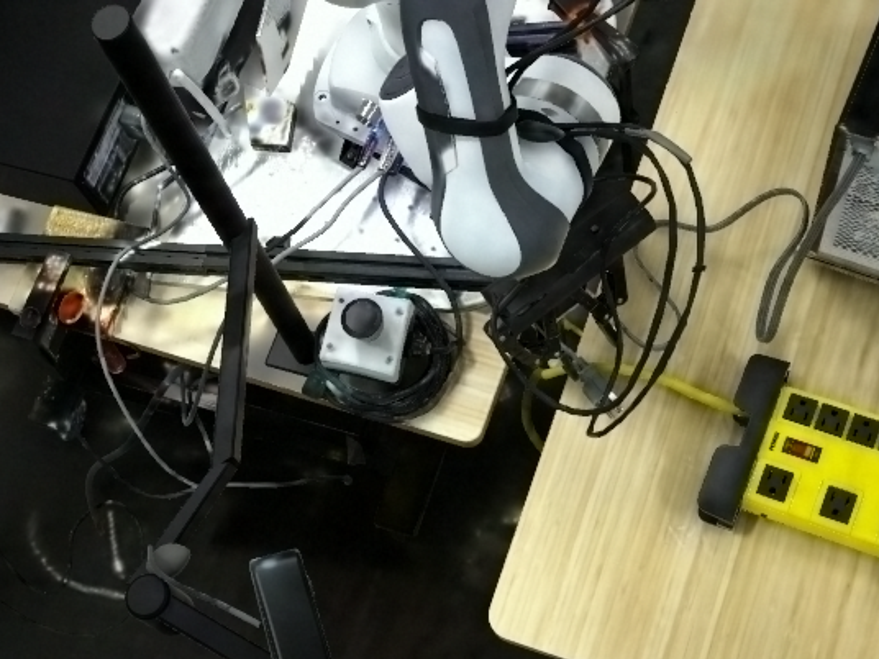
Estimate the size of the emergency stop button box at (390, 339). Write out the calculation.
Real size ≈ 10.2 cm
Endpoints: (326, 326), (429, 348)
Size in pixels = √((429 − 326)² + (348 − 326)²) = 105 px
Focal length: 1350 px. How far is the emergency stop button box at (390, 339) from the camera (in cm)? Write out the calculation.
Distance = focal length × real size ÷ size in pixels = 1350 × 10.2 ÷ 105 = 131.1 cm
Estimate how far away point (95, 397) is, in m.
2.356
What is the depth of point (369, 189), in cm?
142.6
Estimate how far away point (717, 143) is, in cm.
137.7
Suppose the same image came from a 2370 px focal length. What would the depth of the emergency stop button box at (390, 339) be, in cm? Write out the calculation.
Distance = focal length × real size ÷ size in pixels = 2370 × 10.2 ÷ 105 = 230.2 cm
